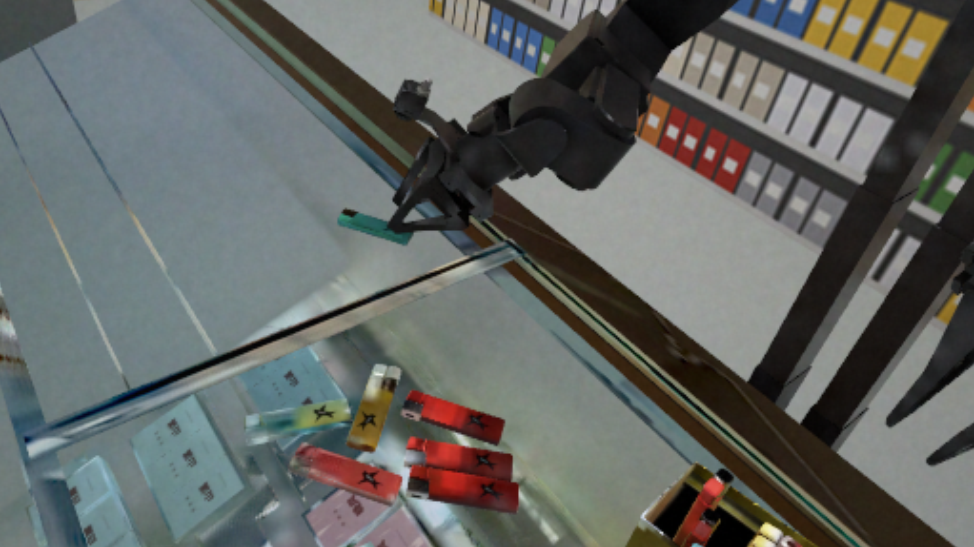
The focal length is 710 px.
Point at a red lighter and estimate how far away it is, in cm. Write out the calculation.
Pixel: (490, 435)
Edges: (404, 401), (503, 433)
Size in the image = sqrt((503 - 404)^2 + (433 - 401)^2) = 104 px
Physical size ≈ 8.1 cm
Distance = focal length * physical size / size in the image = 710 * 8.1 / 104 = 55.3 cm
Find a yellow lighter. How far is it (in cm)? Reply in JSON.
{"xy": [376, 418], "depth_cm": 54.7}
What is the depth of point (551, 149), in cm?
62.6
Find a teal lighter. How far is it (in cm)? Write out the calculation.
Pixel: (349, 220)
Edges: (339, 215), (411, 237)
Size in the image = sqrt((411 - 339)^2 + (237 - 215)^2) = 75 px
Physical size ≈ 8.2 cm
Distance = focal length * physical size / size in the image = 710 * 8.2 / 75 = 77.6 cm
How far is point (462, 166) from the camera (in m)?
0.657
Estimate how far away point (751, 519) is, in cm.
50.9
